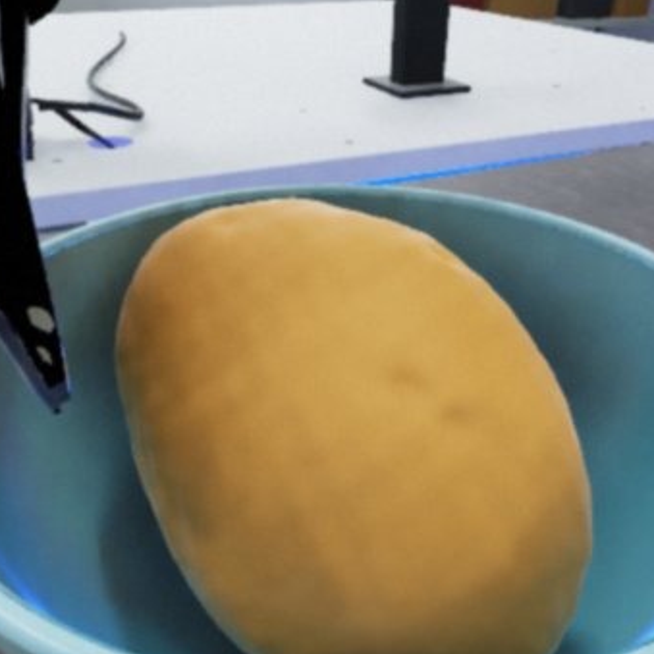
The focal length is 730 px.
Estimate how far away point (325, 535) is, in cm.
7.9
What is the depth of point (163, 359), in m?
0.10
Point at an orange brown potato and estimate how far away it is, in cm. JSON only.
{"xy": [332, 537], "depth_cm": 7.8}
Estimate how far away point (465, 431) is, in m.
0.08
